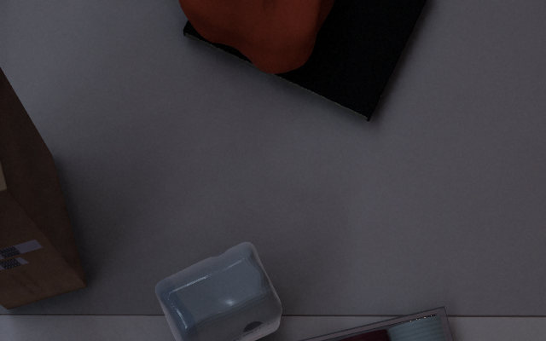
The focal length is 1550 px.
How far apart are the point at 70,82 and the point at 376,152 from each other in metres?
0.240

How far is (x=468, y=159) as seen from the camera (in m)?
1.177

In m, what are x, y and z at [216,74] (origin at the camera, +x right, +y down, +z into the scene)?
(-0.043, -0.073, 1.186)

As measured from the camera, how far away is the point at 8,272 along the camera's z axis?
0.989 m

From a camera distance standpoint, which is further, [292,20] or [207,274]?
[292,20]

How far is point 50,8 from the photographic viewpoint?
119.3 centimetres

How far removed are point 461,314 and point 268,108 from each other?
0.699 feet

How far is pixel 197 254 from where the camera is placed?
3.801 ft

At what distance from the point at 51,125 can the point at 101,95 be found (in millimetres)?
45

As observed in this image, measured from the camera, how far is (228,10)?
3.693 feet

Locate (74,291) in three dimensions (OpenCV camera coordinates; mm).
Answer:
(-147, 90, 1151)

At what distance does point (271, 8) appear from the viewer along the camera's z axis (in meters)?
1.122

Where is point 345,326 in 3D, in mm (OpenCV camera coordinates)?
(54, 116, 1150)

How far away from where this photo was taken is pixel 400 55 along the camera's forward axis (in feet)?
3.909

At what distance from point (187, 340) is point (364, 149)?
0.820 feet

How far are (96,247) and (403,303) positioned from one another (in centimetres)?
23.2

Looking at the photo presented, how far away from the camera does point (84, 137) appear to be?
1174 mm

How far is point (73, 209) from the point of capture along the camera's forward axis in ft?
3.816

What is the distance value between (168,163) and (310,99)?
119mm
